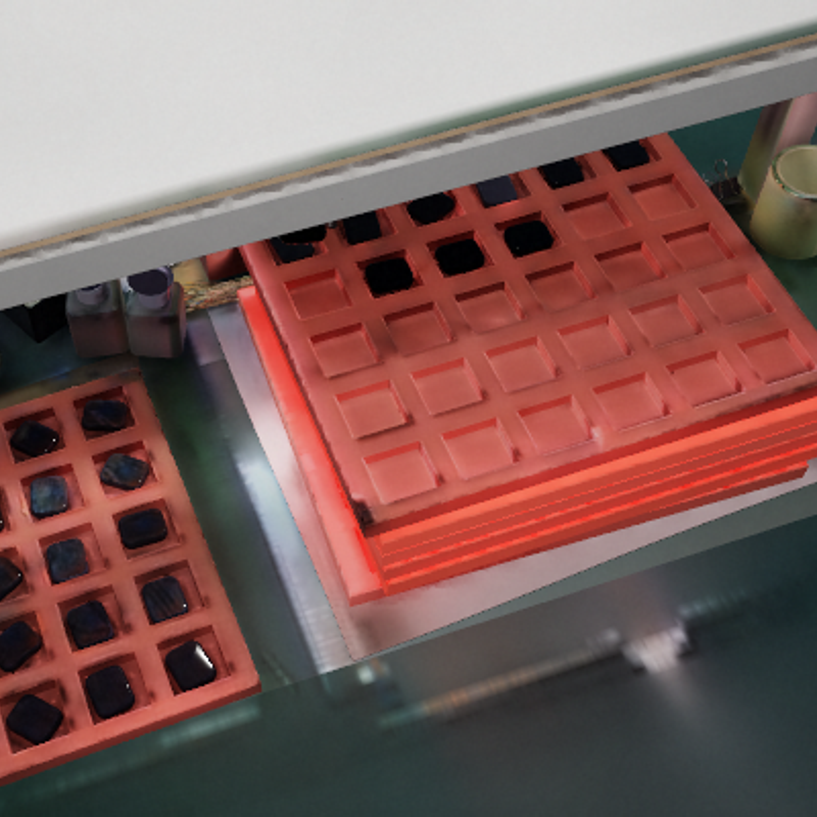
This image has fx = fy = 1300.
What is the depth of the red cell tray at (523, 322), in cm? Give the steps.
Real span ≈ 44.5 cm
Endpoints: (302, 392), (755, 250)
Apparent span = sqrt((755 - 302)^2 + (392 - 250)^2) = 475 px
Distance from the camera = focal length * real span / apparent span = 1300 * 44.5 / 475 = 121.8 cm
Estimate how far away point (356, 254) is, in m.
1.215
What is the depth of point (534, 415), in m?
1.113
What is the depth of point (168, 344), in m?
1.287
